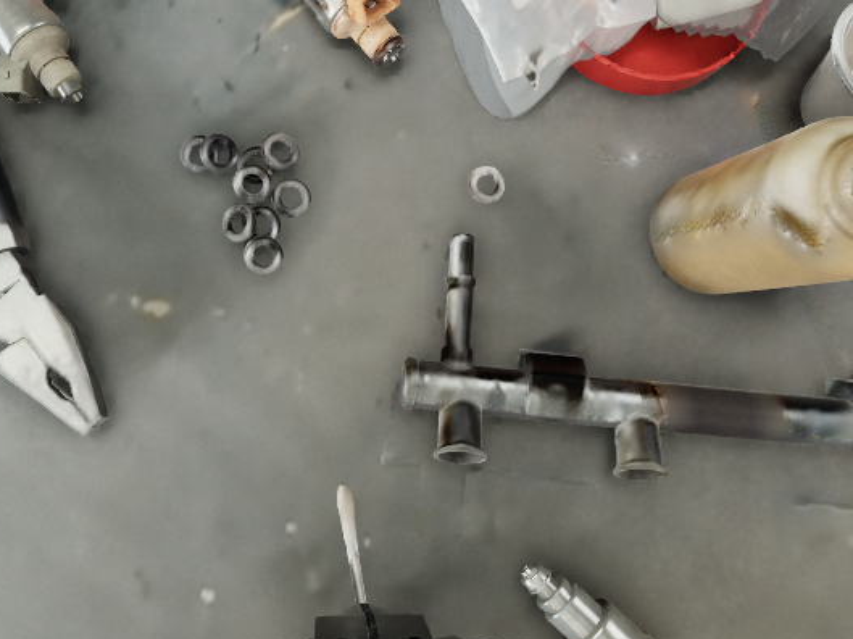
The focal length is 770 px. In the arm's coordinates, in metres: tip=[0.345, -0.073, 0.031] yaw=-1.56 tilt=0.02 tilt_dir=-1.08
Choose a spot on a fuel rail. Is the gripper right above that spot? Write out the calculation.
Fuel rail: at (636, 413)
Spot straight below the gripper: (350, 561)
Gap right in the image ~ 0.101 m
Gap up in the image ~ 0.053 m
Image right, in the arm's axes = (cos(yaw), sin(yaw)) = (cos(-1.56), sin(-1.56)) = (0.011, -1.000)
Image up, in the arm's axes = (-sin(yaw), cos(yaw)) = (1.000, 0.011)
Move = gap right * image right + gap up * image up = 0.101 * (0.011, -1.000) + 0.053 * (1.000, 0.011) = (0.054, -0.100) m
Goal = tip + move = (0.345, -0.073) + (0.054, -0.100) = (0.399, -0.173) m
Length of the move = sqrt(0.054**2 + (-0.100)**2) = 0.114 m
Lined up (within 0.02 m)? 0.114 >= 0.02, so no
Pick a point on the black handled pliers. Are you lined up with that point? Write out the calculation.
Black handled pliers: at (13, 317)
Spot straight below the gripper: (350, 561)
Gap right in the image ~ -0.119 m
Gap up in the image ~ 0.090 m
Image right, in the arm's axes = (cos(yaw), sin(yaw)) = (cos(-1.56), sin(-1.56)) = (0.011, -1.000)
Image up, in the arm's axes = (-sin(yaw), cos(yaw)) = (1.000, 0.011)
Move = gap right * image right + gap up * image up = -0.119 * (0.011, -1.000) + 0.090 * (1.000, 0.011) = (0.089, 0.120) m
Goal = tip + move = (0.345, -0.073) + (0.089, 0.120) = (0.434, 0.047) m
Length of the move = sqrt(0.089**2 + 0.120**2) = 0.149 m
Lined up (within 0.02 m)? 0.149 >= 0.02, so no
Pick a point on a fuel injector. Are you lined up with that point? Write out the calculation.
Fuel injector: at (558, 594)
Spot straight below the gripper: (350, 561)
Gap right in the image ~ 0.071 m
Gap up in the image ~ -0.009 m
Image right, in the arm's axes = (cos(yaw), sin(yaw)) = (cos(-1.56), sin(-1.56)) = (0.011, -1.000)
Image up, in the arm's axes = (-sin(yaw), cos(yaw)) = (1.000, 0.011)
Move = gap right * image right + gap up * image up = 0.071 * (0.011, -1.000) + (-0.009) * (1.000, 0.011) = (-0.008, -0.071) m
Goal = tip + move = (0.345, -0.073) + (-0.008, -0.071) = (0.337, -0.144) m
Length of the move = sqrt((-0.008)**2 + (-0.071)**2) = 0.071 m
Lined up (within 0.02 m)? 0.071 >= 0.02, so no
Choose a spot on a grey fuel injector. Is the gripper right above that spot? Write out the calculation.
Grey fuel injector: at (23, 26)
Spot straight below the gripper: (350, 561)
Gap right in the image ~ -0.114 m
Gap up in the image ~ 0.192 m
Image right, in the arm's axes = (cos(yaw), sin(yaw)) = (cos(-1.56), sin(-1.56)) = (0.011, -1.000)
Image up, in the arm's axes = (-sin(yaw), cos(yaw)) = (1.000, 0.011)
Move = gap right * image right + gap up * image up = -0.114 * (0.011, -1.000) + 0.192 * (1.000, 0.011) = (0.191, 0.116) m
Goal = tip + move = (0.345, -0.073) + (0.191, 0.116) = (0.536, 0.043) m
Length of the move = sqrt(0.191**2 + 0.116**2) = 0.223 m
Lined up (within 0.02 m)? 0.223 >= 0.02, so no
